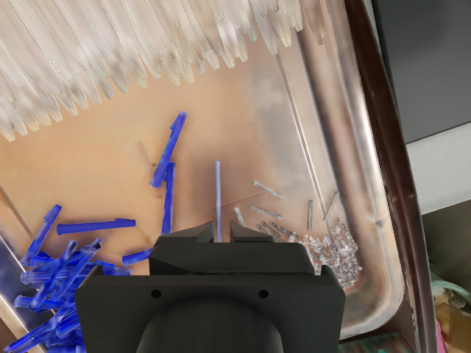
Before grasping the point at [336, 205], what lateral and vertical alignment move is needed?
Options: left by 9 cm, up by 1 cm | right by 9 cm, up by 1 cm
right by 9 cm, up by 1 cm
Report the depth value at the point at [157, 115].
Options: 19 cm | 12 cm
19 cm
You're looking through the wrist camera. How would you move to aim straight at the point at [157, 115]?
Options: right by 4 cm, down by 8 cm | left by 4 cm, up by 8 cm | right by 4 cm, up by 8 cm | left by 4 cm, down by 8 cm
left by 4 cm, up by 8 cm
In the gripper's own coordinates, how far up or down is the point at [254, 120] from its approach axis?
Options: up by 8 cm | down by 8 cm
up by 8 cm
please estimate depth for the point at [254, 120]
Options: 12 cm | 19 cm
19 cm
